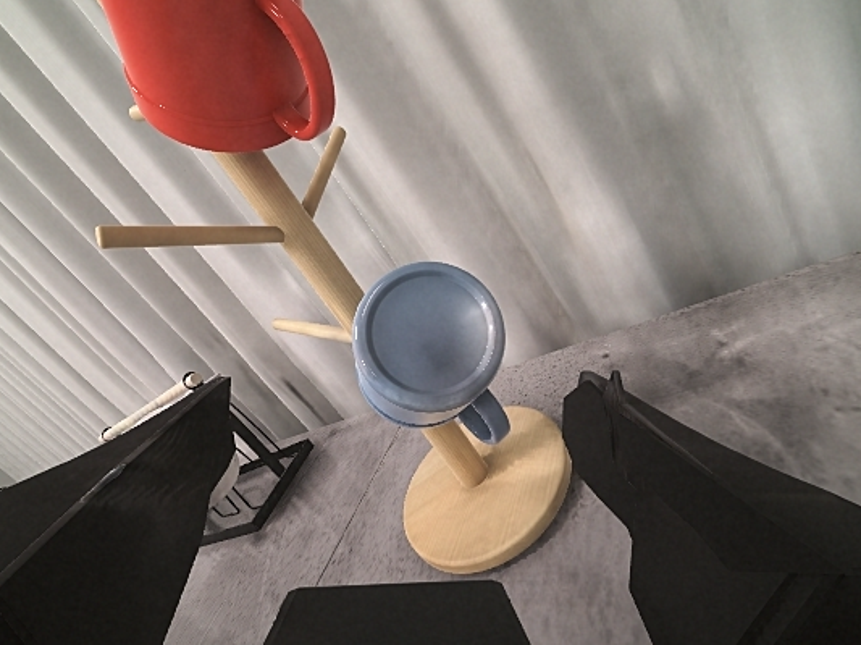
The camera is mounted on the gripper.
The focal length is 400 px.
Edge to edge, the blue cup at x=403, y=364 spans 5.9 cm.
Of the blue cup at x=403, y=364 and the black wire rack at x=275, y=464, the shallower in depth is the blue cup.
